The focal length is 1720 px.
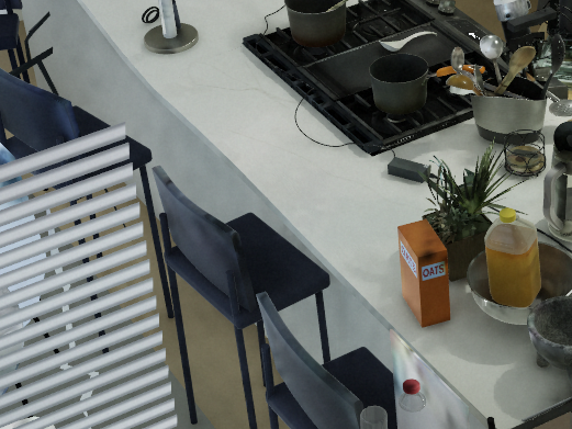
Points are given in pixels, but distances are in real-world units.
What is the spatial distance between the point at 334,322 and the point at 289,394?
68.1 centimetres

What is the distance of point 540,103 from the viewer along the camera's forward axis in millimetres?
4665

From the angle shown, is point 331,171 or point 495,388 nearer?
point 495,388

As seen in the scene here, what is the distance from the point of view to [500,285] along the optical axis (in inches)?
162.70

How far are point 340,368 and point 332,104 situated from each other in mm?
890

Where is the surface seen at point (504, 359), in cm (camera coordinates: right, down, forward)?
(51.3, 34.0, 401.4)

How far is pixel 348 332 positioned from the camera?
494.7cm

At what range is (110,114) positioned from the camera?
20.616 feet

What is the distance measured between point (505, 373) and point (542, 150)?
939mm

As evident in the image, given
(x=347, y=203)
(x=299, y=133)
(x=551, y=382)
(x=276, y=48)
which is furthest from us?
(x=276, y=48)

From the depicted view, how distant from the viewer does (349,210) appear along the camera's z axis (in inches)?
179.83

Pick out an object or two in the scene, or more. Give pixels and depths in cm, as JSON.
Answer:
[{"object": "grey saucepan", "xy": [402, 88], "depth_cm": 480.3}, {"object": "stone mortar", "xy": [571, 330], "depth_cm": 398.1}, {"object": "large grey pot", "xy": [309, 34], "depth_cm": 519.1}, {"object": "orange cardboard carton", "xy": [428, 248], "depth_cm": 403.8}, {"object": "bar stool", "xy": [249, 256], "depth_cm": 486.5}]

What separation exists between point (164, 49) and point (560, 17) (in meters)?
1.26

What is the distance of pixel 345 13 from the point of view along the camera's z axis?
17.120 feet

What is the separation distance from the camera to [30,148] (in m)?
5.44

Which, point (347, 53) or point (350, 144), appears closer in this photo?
point (350, 144)

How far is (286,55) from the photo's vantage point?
204.93 inches

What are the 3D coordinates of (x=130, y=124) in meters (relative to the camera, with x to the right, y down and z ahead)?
(-0.553, -0.319, 6.111)
